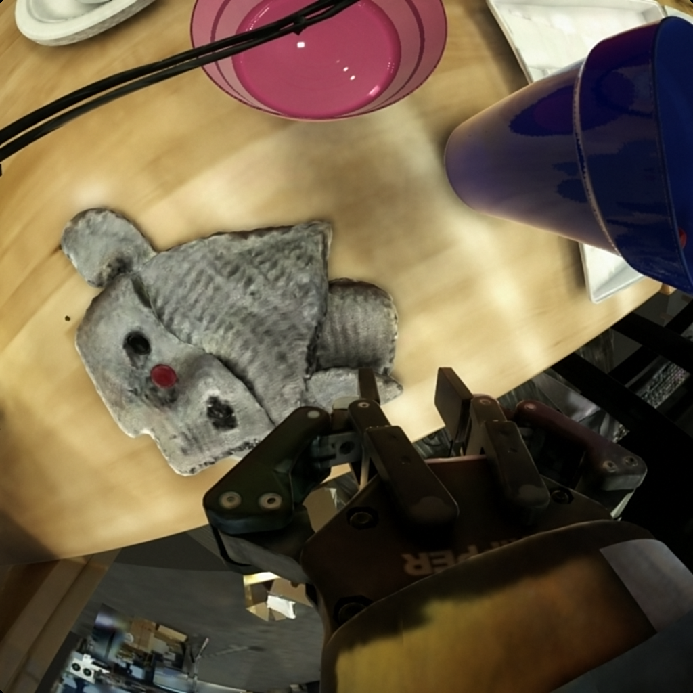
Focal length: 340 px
Q: How far are the spot at pixel (x=409, y=211) and the grey knitted animal seen at (x=187, y=338) from each other?
A: 6.0 inches
Q: How far are the spot at pixel (x=246, y=340) and the spot at pixel (x=93, y=137) from each other?
A: 6.5 inches
Q: How far are the spot at pixel (x=680, y=476) and the spot at pixel (x=644, y=229) from each other?
A: 27.9 inches
Q: How far are the spot at pixel (x=450, y=309) and the spot at pixel (x=291, y=511) from each other?
A: 6.8 inches
Q: From where the camera stands, is the spot at pixel (x=644, y=229) or the grey knitted animal seen at (x=187, y=338) closer?
A: the spot at pixel (x=644, y=229)
Q: Please tell me the depth of the spot at pixel (x=450, y=309) as seen from the camera.
A: 8.3 inches
